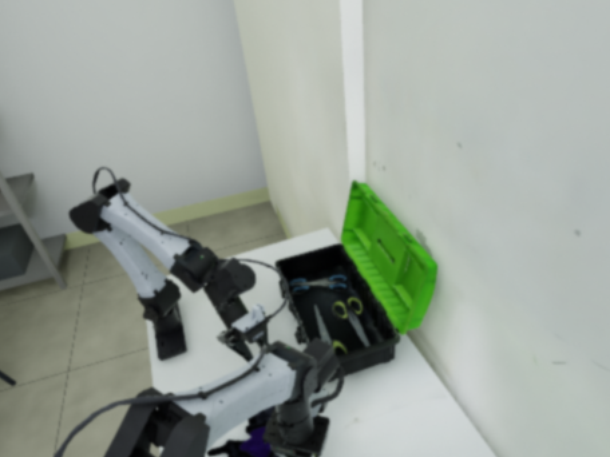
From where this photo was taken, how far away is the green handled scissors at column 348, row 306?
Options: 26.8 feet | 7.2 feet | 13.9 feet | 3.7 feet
3.7 feet

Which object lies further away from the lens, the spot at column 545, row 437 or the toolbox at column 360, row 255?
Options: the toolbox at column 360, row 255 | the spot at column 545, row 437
the toolbox at column 360, row 255

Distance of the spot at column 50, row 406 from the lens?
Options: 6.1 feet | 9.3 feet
6.1 feet

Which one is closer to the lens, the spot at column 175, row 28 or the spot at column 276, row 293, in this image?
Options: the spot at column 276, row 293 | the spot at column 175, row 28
the spot at column 276, row 293

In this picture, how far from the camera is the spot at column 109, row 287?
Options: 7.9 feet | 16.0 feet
7.9 feet

